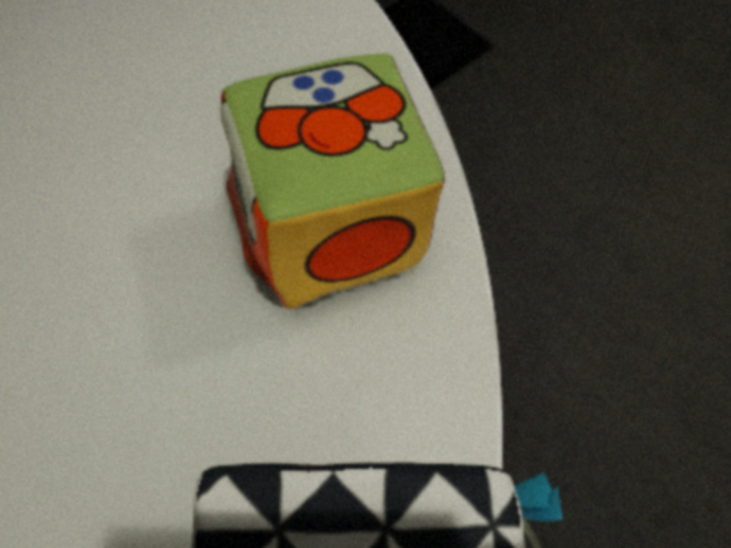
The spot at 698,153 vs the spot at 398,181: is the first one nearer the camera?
No
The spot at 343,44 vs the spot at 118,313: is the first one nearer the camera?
No
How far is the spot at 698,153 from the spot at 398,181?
122.8 centimeters
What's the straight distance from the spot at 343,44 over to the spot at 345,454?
24.7 centimeters
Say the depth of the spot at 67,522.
27.2 centimeters
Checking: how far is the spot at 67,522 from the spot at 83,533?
0.8 centimeters
